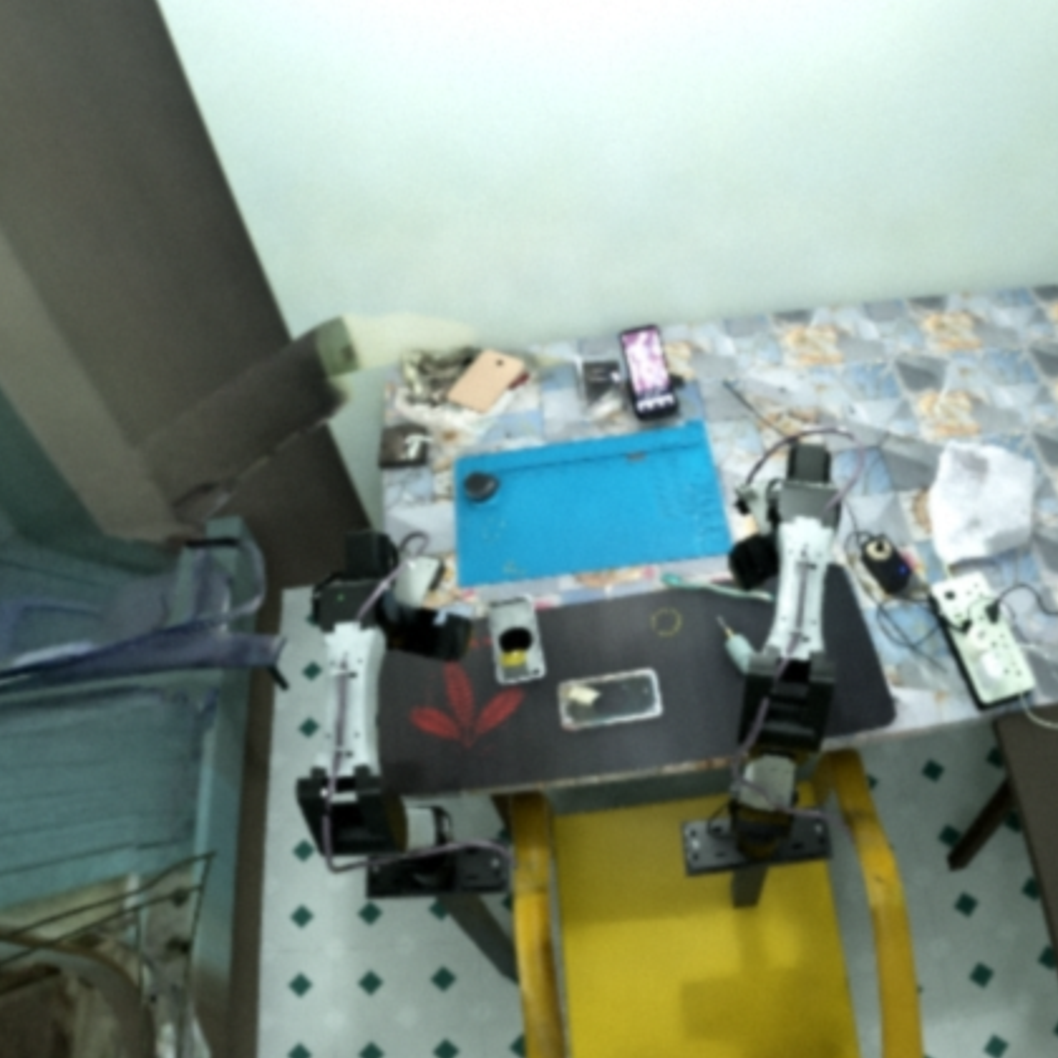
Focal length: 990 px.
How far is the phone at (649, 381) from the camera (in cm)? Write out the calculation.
Real span ≈ 16.0 cm
Opposite edges: (637, 327), (657, 413)
Span in pixels = √((657 − 637)² + (413 − 327)²) = 88 px
Depth = focal length × real span / span in pixels = 990 × 16.0 / 88 = 180.0 cm
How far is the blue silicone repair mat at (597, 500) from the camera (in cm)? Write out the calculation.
Real span ≈ 46.6 cm
Opposite edges: (456, 519), (717, 485)
Span in pixels = √((717 − 456)² + (519 − 485)²) = 263 px
Depth = focal length × real span / span in pixels = 990 × 46.6 / 263 = 175.4 cm
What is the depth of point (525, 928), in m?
1.403
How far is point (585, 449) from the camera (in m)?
1.803
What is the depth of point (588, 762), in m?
1.435
